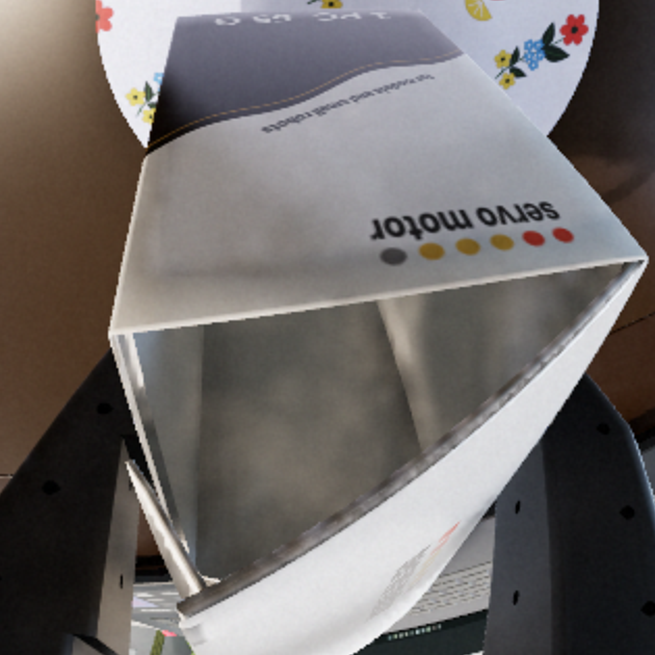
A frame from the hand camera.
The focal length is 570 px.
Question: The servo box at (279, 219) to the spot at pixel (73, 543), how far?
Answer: That's roughly 31 millimeters.

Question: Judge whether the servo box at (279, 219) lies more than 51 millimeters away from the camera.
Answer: Nope.

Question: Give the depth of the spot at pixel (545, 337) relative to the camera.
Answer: 51 millimeters, roughly.

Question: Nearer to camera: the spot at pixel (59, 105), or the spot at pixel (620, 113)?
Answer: The spot at pixel (59, 105) is the nearer one.

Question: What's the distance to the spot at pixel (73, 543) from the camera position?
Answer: Roughly 42 millimeters from the viewpoint.

